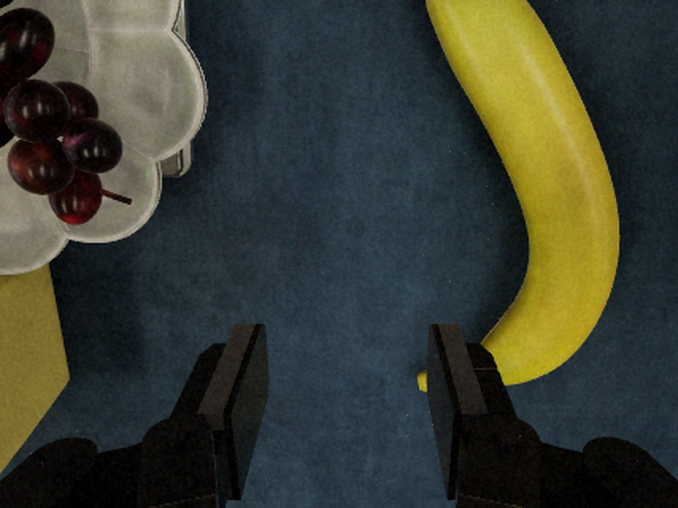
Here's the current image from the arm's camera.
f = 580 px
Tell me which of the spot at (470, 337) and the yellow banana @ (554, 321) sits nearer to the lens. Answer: yellow banana @ (554, 321)
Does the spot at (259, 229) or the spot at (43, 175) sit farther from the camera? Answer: spot at (259, 229)
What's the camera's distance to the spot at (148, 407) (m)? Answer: 0.296
